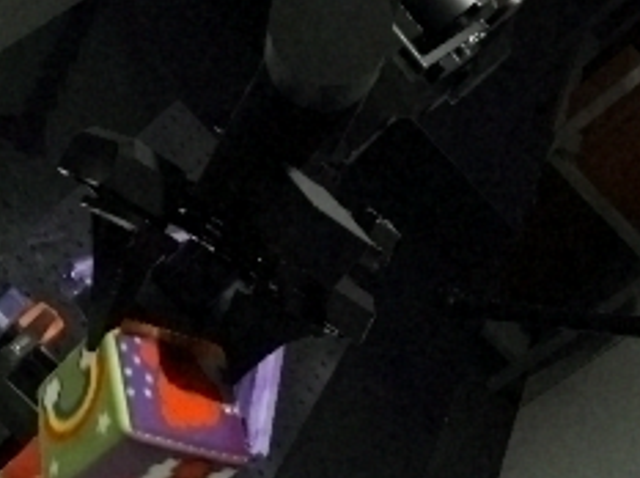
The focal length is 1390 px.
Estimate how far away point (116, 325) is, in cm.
69.9
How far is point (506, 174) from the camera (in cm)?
177.3
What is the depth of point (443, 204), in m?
1.71
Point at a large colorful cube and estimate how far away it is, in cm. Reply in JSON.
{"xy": [155, 429], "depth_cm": 67.0}
